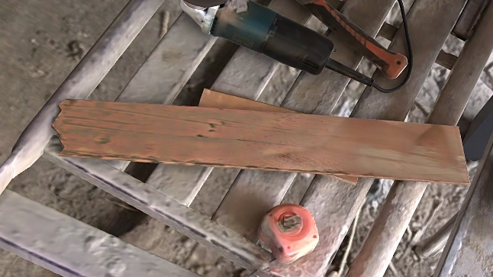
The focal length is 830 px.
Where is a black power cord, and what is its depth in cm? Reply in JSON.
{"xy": [405, 19], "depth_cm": 131.8}
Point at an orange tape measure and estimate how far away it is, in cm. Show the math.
Position in the image: (280, 235)
Edge pixels: (276, 205), (299, 257)
Span in pixels = √((299 - 276)² + (257 - 205)²) = 57 px
Actual span ≈ 7.5 cm
Distance from the camera = focal length · actual span / span in pixels = 830 · 7.5 / 57 = 109.2 cm
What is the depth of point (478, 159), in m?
2.31
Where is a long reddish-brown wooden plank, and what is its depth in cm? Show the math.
Position in the image: (211, 146)
Edge pixels: (51, 125), (464, 155)
Span in pixels = √((464 - 51)² + (155 - 125)²) = 414 px
Actual span ≈ 59.6 cm
Distance from the camera = focal length · actual span / span in pixels = 830 · 59.6 / 414 = 119.5 cm
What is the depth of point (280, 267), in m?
1.10
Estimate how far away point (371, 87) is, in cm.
126.9
